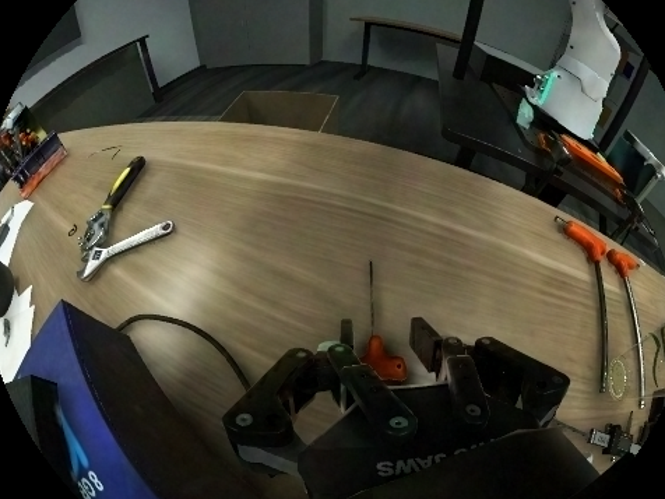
<question>Looking at this photo, what's the depth of the orange spirit level at <597, 165>? Use m. No need to be exact.</question>
<answer>0.24 m</answer>
<question>What's the length of the vector from the orange spirit level at <597, 165> to the spot at pixel <179, 308>? Use m. No need to be exact.</question>
<answer>0.63 m</answer>
<question>Measure how far the spot at pixel <243, 327> and the wrench at <94, 256> are from each other. Use m. No need to be exact.</question>
<answer>0.22 m</answer>
<question>At what distance from the camera does the wrench at <94, 256> appear? Use m. No need to be exact.</question>
<answer>0.19 m</answer>
<question>Depth estimate for the spot at pixel <243, 327>, please. Use m. No need to be exact.</question>
<answer>0.18 m</answer>
<question>Determine whether the spot at pixel <310, 109> is positioned at a distance of less than 1.4 m from the camera. Answer yes or no.</question>
<answer>yes</answer>
